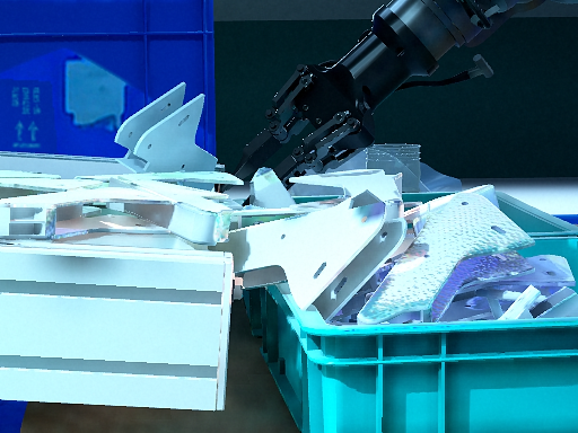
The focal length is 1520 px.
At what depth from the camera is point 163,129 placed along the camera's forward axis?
3.500ft

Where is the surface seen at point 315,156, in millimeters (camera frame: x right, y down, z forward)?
(22, -49, 1235)

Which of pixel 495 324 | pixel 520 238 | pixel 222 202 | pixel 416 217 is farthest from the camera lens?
pixel 222 202

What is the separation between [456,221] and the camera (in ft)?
2.896

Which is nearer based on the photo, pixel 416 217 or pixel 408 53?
pixel 416 217

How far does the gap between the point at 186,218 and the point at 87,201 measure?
0.058m

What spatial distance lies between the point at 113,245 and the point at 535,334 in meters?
0.236

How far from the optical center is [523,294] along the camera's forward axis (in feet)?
2.704

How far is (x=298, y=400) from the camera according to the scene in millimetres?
942

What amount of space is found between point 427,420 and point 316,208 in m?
0.197

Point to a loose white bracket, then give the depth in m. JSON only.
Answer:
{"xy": [36, 214], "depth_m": 0.834}

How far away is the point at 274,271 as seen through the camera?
2.973 feet

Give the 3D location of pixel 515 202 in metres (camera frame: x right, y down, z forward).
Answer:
(0.206, -0.013, 1.382)

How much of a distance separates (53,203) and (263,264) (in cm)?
13.0

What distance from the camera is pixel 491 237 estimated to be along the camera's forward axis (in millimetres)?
864

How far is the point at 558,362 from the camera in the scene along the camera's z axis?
81.3 centimetres

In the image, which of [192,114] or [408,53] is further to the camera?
[408,53]

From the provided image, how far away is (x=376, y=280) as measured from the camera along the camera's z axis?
880 mm
